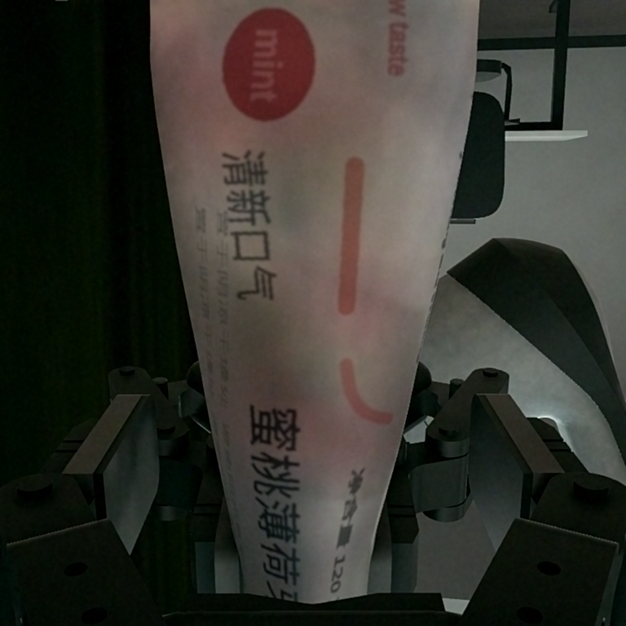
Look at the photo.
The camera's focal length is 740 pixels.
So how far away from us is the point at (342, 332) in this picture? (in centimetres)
Roughly 12.8 cm.
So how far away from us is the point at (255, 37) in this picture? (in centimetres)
Roughly 12.2 cm.
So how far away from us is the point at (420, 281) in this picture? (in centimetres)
Roughly 13.1 cm.
